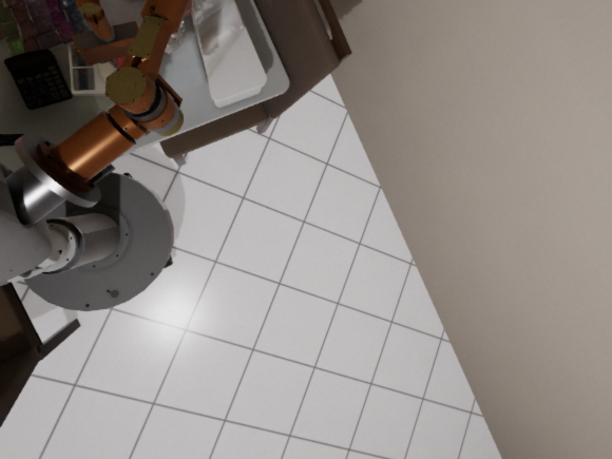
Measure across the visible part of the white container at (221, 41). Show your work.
Physical span ≈ 15.2 cm
Opposite edges: (199, 46), (249, 35)
Span in the image = √((249 − 199)² + (46 − 35)²) = 51 px
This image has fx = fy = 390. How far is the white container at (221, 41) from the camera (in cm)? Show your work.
Distance from the camera = focal length × physical span ÷ span in the image = 390 × 15.2 ÷ 51 = 116.2 cm
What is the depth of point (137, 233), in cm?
155.8
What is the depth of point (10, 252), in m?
0.687
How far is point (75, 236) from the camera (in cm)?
111.5
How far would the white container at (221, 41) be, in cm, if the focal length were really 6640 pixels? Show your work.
Distance from the camera = focal length × physical span ÷ span in the image = 6640 × 15.2 ÷ 51 = 1979.0 cm
